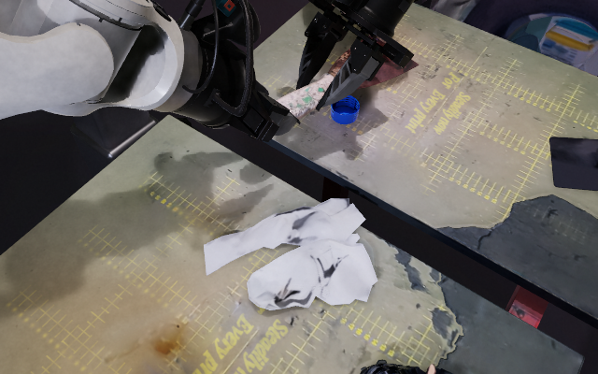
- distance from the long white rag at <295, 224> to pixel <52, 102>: 35.3 centimeters
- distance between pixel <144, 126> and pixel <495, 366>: 69.0 centimeters
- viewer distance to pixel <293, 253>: 62.1 centimeters
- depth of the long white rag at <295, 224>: 64.5 centimeters
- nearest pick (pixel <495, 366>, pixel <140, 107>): pixel <140, 107>
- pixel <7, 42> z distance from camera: 31.4 centimeters
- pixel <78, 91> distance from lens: 34.8 centimeters
